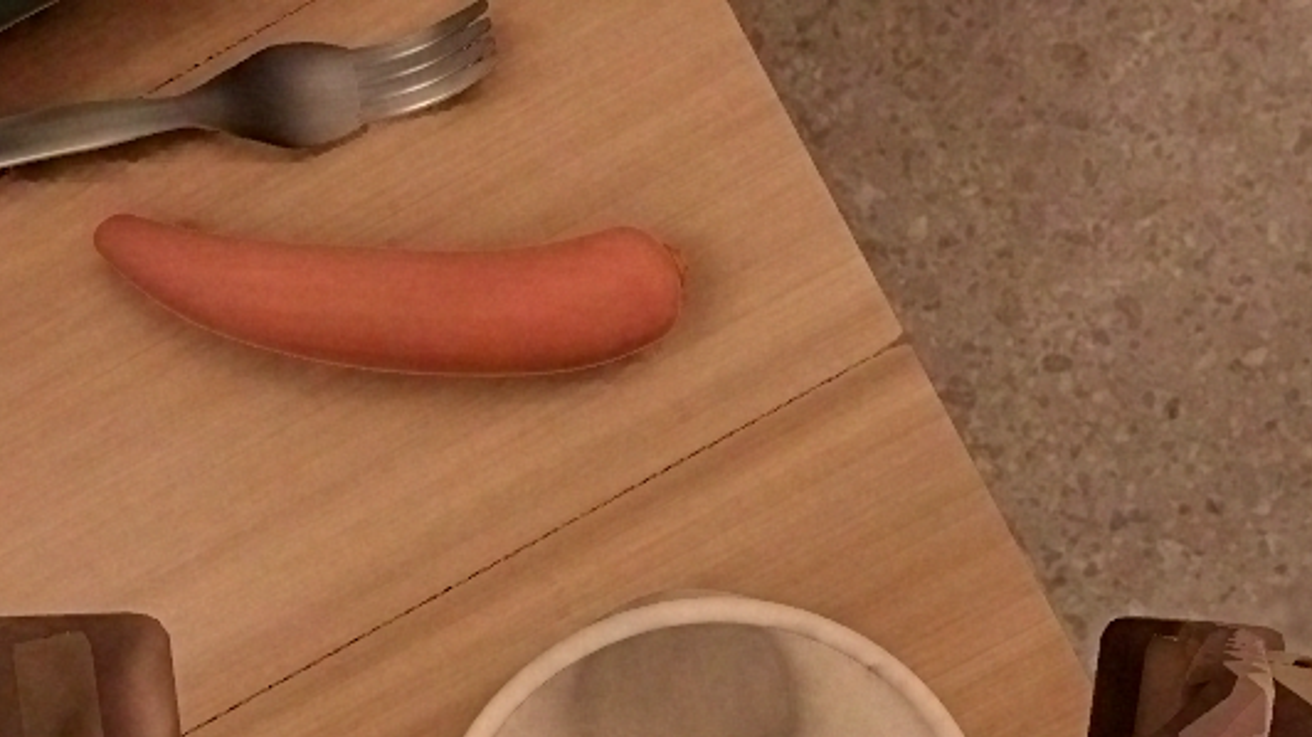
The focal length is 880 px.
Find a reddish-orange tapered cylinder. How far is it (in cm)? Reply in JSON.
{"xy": [533, 319], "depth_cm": 20.1}
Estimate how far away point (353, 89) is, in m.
0.227
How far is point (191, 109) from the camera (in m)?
0.221
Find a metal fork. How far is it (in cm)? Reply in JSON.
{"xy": [373, 77], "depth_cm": 22.7}
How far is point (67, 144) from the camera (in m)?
0.219
